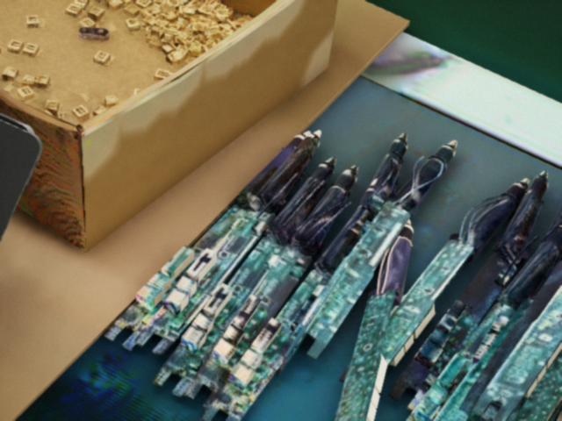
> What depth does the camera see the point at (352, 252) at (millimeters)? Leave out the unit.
823
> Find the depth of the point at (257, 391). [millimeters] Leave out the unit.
777
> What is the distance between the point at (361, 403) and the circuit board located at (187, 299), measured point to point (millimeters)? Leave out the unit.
95
